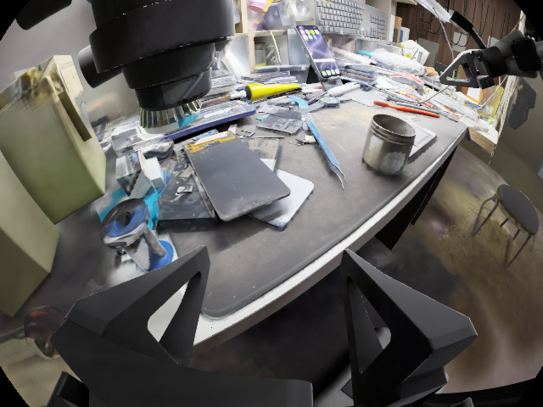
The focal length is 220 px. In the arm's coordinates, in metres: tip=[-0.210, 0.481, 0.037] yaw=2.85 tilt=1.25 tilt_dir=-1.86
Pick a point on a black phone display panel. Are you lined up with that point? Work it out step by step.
Black phone display panel: at (224, 152)
Where the gripper would land if lowered straight down: (276, 293)
Offset right in the image ≈ -0.067 m
Offset up in the image ≈ 0.160 m
Image right, in the arm's axes = (cos(yaw), sin(yaw)) = (cos(2.85), sin(2.85)) = (-0.958, 0.287)
Image up, in the arm's axes = (-sin(yaw), cos(yaw)) = (-0.287, -0.958)
Move = offset right * image right + offset up * image up = -0.067 * (-0.958, 0.287) + 0.160 * (-0.287, -0.958) = (0.018, -0.173) m
New position = tip + move = (-0.210, 0.481) + (0.018, -0.173) = (-0.192, 0.308) m
Distance to move = sqrt(0.018^2 + (-0.173)^2) = 0.174 m
Lined up (within 0.02 m)? 0.174 >= 0.02, so no
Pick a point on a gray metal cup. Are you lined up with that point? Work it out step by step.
Gray metal cup: at (387, 142)
Where the gripper would land if lowered straight down: (276, 293)
Offset right in the image ≈ 0.119 m
Offset up in the image ≈ 0.142 m
Image right, in the arm's axes = (cos(yaw), sin(yaw)) = (cos(2.85), sin(2.85)) = (-0.958, 0.287)
Image up, in the arm's axes = (-sin(yaw), cos(yaw)) = (-0.287, -0.958)
Move = offset right * image right + offset up * image up = 0.119 * (-0.958, 0.287) + 0.142 * (-0.287, -0.958) = (-0.155, -0.102) m
New position = tip + move = (-0.210, 0.481) + (-0.155, -0.102) = (-0.365, 0.379) m
Distance to move = sqrt((-0.155)^2 + (-0.102)^2) = 0.186 m
Lined up (within 0.02 m)? 0.186 >= 0.02, so no
